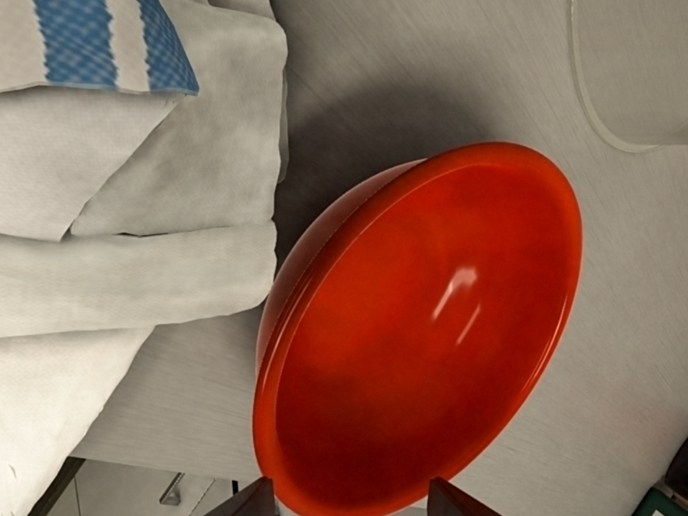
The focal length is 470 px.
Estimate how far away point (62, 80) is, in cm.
7.4
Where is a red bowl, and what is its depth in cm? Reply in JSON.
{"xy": [404, 258], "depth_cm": 23.4}
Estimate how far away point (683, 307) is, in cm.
51.1
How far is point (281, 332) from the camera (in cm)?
13.5
